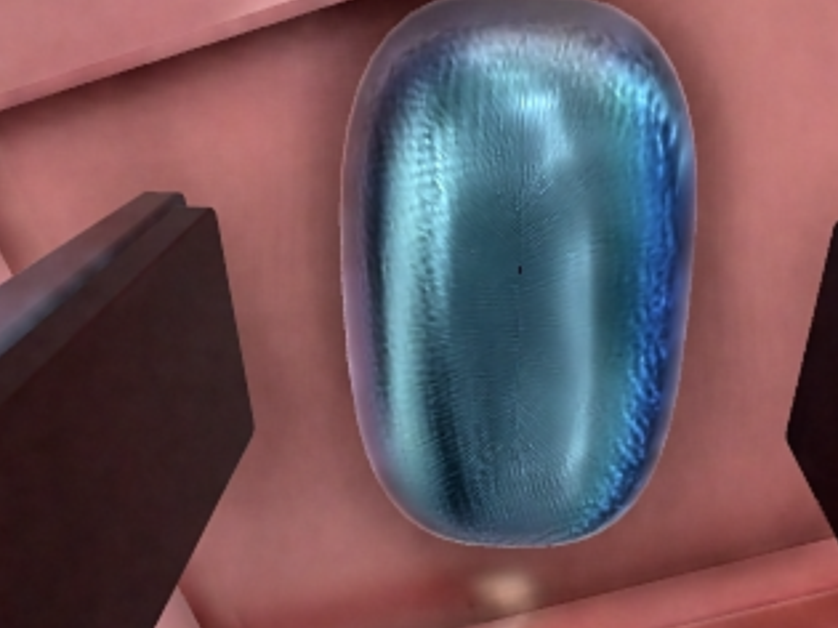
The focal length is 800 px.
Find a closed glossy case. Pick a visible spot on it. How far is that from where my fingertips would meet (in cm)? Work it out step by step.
Where the fingertips would meet: at (524, 330), depth ≈ 7.6 cm
Closed glossy case: at (583, 123), depth ≈ 7.4 cm
Ahead = object depth − fingertip depth = 7.4 − 7.6 = -0.2 cm
Right of the fingertips ≈ 0.6 cm
Down from the fingertips ≈ -1.9 cm
Straight-line distance = √(ahead² + right² + down²) = √((-0.2)² + 0.6² + (-1.9)²) = 2.0 cm
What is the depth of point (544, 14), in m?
0.076
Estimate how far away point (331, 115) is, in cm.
9.2
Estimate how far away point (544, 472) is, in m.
0.087
